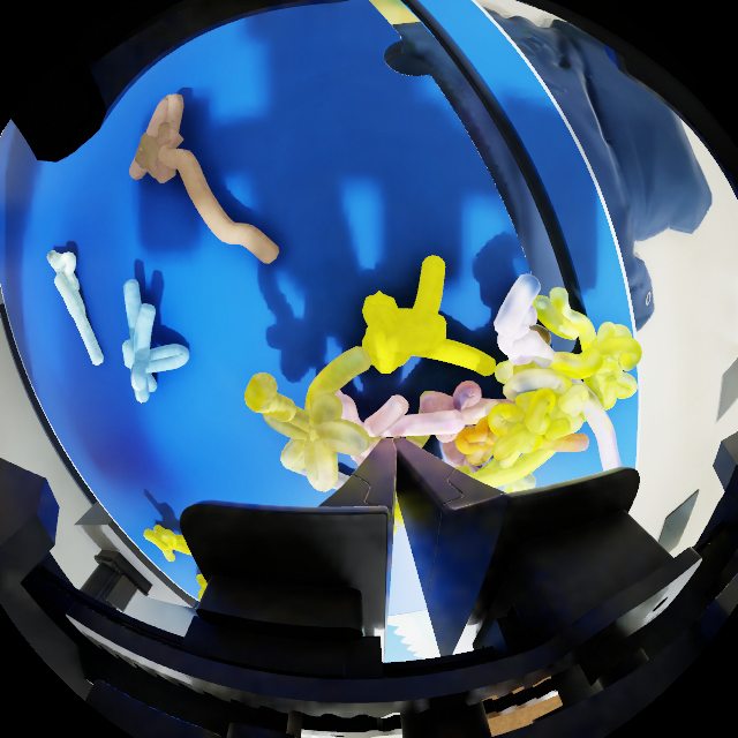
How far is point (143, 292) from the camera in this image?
0.362ft

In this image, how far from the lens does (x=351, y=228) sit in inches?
3.85

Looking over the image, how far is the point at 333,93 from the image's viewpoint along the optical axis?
0.079m

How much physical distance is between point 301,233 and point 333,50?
0.084 metres

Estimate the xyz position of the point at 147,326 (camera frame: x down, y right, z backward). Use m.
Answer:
(-0.017, -0.091, -0.099)

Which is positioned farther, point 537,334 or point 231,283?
point 231,283

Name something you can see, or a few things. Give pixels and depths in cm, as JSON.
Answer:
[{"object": "pale pink flower", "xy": [394, 419], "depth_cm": 10.5}, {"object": "light blue flower", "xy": [138, 341], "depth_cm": 9.9}, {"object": "yellow pipe cleaner flower", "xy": [406, 336], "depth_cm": 8.3}, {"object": "brown pipe cleaner flower", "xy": [165, 133], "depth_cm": 6.9}]

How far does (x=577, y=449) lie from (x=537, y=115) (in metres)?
0.136

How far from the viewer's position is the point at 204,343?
0.381 feet

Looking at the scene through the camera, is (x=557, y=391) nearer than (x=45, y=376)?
Yes

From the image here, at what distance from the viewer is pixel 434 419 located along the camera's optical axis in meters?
0.100

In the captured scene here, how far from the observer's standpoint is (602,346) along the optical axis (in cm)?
8.1

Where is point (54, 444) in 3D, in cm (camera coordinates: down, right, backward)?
(13.9, -57.8, -32.3)

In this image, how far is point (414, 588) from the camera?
0.535ft

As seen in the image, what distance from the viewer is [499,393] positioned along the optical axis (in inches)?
4.47

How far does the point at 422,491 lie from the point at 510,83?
0.485ft

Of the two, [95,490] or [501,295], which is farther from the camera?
[95,490]

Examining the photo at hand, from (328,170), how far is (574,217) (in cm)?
9.5
